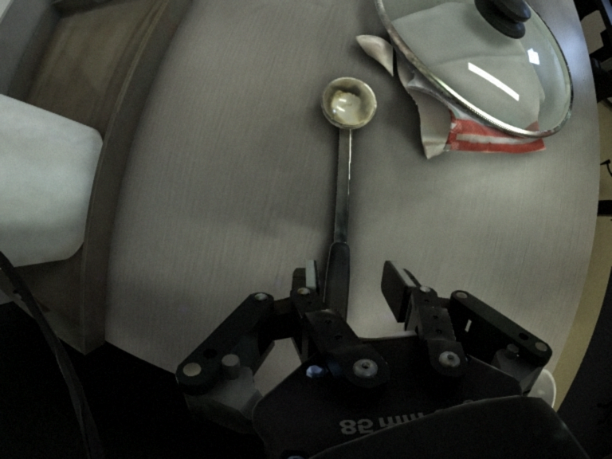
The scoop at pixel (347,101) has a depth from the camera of 0.210 m.
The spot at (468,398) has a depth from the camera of 0.061 m.
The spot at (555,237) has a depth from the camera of 0.210 m.
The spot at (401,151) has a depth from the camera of 0.214 m.
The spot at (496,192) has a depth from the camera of 0.212 m.
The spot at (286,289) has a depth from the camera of 0.222 m.
